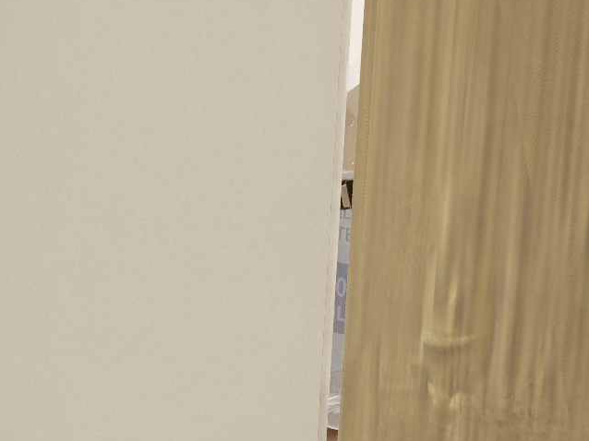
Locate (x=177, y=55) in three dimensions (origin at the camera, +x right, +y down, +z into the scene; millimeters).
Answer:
(-71, -100, 1490)

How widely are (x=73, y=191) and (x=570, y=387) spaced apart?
340 millimetres

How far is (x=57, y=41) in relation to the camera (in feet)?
4.974

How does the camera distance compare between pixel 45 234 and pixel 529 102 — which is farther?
pixel 45 234

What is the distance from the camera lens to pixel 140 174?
1522 mm

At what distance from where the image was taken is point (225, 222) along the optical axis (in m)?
1.510

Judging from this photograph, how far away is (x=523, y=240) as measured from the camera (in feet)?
4.667

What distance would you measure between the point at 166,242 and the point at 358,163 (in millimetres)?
141

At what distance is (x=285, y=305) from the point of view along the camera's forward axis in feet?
4.960

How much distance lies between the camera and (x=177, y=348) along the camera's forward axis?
154.7 cm

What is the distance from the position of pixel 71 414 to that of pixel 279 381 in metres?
0.150

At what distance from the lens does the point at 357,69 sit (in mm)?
1539

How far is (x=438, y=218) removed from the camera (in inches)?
57.02

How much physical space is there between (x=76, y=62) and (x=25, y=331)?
7.36 inches

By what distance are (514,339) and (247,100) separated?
216 millimetres

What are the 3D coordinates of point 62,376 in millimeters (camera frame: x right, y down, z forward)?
(-150, 101, 1583)

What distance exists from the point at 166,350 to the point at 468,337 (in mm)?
206

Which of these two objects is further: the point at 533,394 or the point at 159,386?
the point at 159,386

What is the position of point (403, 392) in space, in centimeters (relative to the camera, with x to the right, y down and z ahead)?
(6.6, 10.5, 149.2)

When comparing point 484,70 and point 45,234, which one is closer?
point 484,70

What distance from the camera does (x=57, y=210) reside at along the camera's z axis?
1550mm
